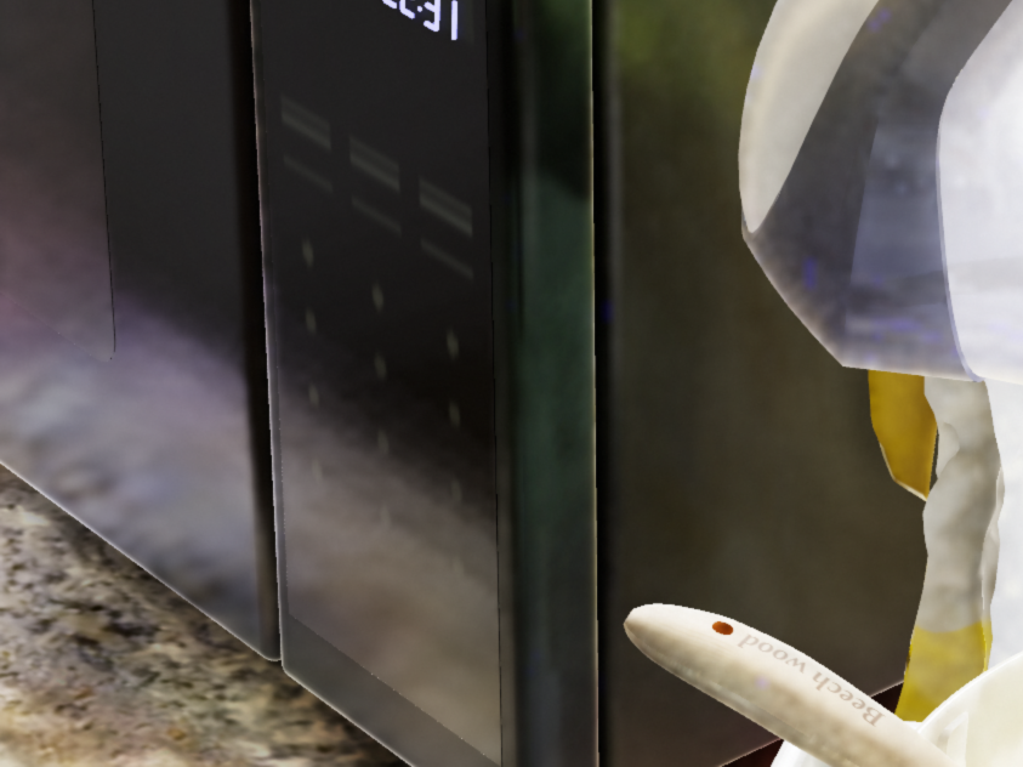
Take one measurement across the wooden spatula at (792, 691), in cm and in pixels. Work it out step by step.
Physical size ≈ 2.1 cm
Edges: (769, 731), (812, 659)
Apparent size = √((812 − 769)² + (731 − 659)²) = 84 px
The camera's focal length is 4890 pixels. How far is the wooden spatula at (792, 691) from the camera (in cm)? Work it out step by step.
Depth = focal length × physical size ÷ apparent size = 4890 × 2.1 ÷ 84 = 122.2 cm
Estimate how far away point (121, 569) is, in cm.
160.6
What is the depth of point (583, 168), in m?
1.341
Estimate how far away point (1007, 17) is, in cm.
87.3
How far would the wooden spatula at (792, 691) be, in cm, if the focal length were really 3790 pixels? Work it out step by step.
Depth = focal length × physical size ÷ apparent size = 3790 × 2.1 ÷ 84 = 94.8 cm
